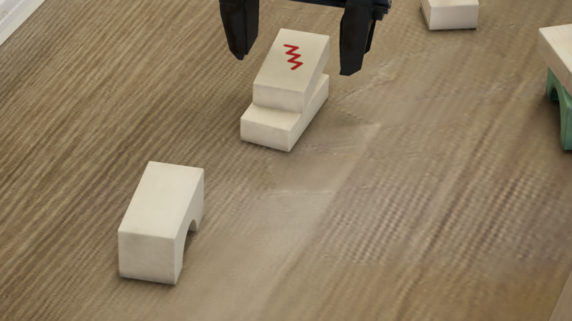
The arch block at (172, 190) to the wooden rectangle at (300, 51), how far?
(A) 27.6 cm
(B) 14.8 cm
(B) 14.8 cm
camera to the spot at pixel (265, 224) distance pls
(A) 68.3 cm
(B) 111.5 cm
(B) 111.5 cm
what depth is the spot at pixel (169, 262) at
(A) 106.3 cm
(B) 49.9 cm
(A) 106.3 cm
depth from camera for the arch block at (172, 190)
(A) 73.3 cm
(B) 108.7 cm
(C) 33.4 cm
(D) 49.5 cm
(B) 108.7 cm
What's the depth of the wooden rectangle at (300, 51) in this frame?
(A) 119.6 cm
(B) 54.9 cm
(A) 119.6 cm
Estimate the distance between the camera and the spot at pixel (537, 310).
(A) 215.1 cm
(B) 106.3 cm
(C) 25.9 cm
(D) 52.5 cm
(B) 106.3 cm
